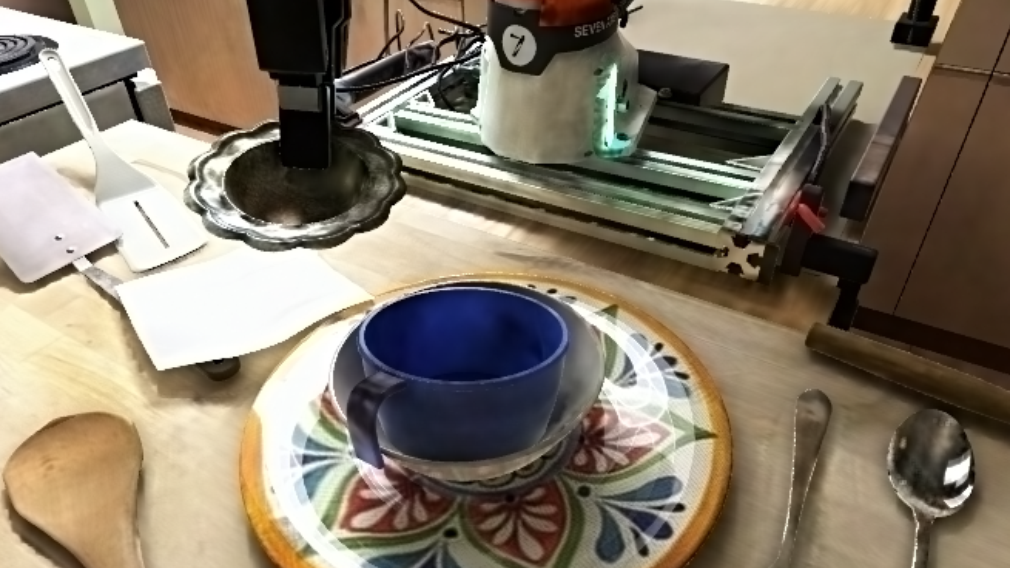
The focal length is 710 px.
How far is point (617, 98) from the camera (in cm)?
70.2
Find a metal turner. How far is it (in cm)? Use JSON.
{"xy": [26, 229], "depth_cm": 55.7}
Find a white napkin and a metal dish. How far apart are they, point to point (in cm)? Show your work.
White napkin: at (253, 294), depth ≈ 51.7 cm
Metal dish: at (265, 206), depth ≈ 32.4 cm
Difference across the image ≈ 8.0 cm
Depth difference = 51.7 − 32.4 = 19.3 cm
Straight-line distance = √(difference across the image² + depth difference²) = √(8.0² + 19.3²) = 20.9 cm
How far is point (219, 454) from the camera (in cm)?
40.3
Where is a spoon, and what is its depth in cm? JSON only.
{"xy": [942, 451], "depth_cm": 38.2}
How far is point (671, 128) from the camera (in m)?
0.813
